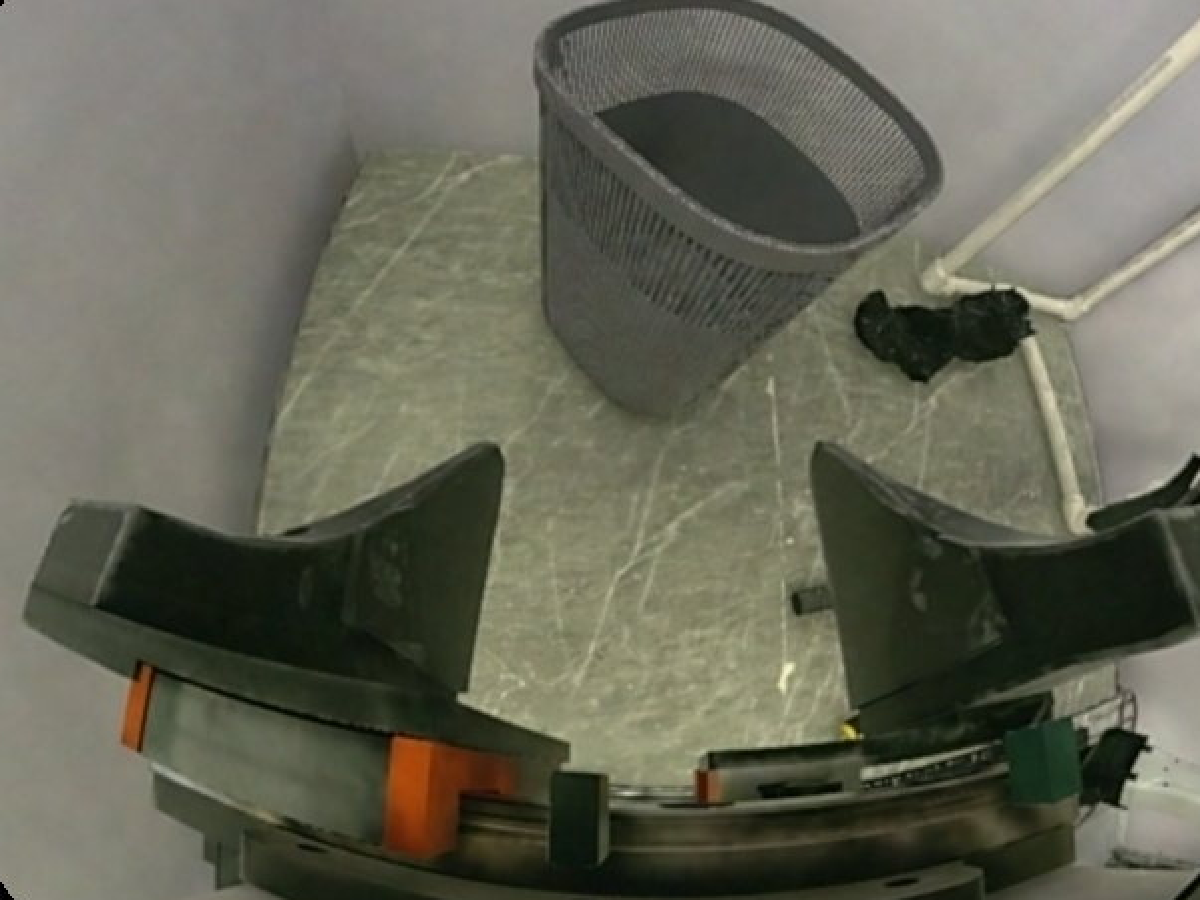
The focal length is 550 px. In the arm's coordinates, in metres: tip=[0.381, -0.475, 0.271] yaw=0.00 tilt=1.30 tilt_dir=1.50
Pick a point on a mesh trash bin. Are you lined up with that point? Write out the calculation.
Mesh trash bin: at (689, 208)
Going straight down, the gripper lands at: (562, 565)
Gap right in the image ≈ 0.029 m
Gap up in the image ≈ 0.135 m
Image right, in the arm's axes = (cos(yaw), sin(yaw)) = (cos(0.00), sin(0.00)) = (1.000, 0.000)
Image up, in the arm's axes = (-sin(yaw), cos(yaw)) = (0.000, 1.000)
Move = gap right * image right + gap up * image up = 0.029 * (1.000, 0.000) + 0.135 * (0.000, 1.000) = (0.029, 0.135) m
Goal = tip + move = (0.381, -0.475) + (0.029, 0.135) = (0.410, -0.340) m
Length of the move = sqrt(0.029^2 + 0.135^2) = 0.138 m
Lined up (within 0.02 m)? 0.138 >= 0.02, so no
